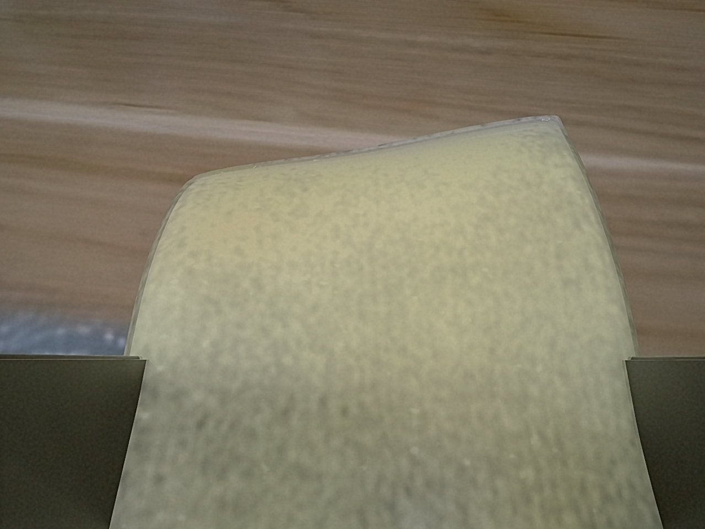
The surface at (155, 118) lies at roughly 23.7 centimeters from the camera.
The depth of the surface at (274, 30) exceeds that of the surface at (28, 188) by 6.1 centimeters.
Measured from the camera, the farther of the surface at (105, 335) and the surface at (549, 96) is the surface at (549, 96).
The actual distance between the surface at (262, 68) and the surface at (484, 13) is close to 10.7 centimeters.
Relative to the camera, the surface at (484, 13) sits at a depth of 28.3 centimeters.
